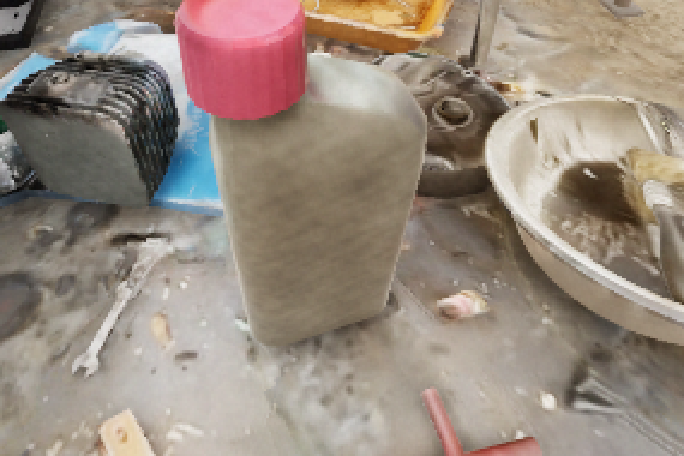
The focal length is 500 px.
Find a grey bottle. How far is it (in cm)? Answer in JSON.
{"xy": [306, 270], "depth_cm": 29.9}
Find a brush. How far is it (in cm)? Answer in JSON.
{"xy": [670, 181], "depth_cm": 42.5}
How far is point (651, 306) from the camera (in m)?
0.291
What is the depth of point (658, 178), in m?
0.426
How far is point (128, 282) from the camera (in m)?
0.418
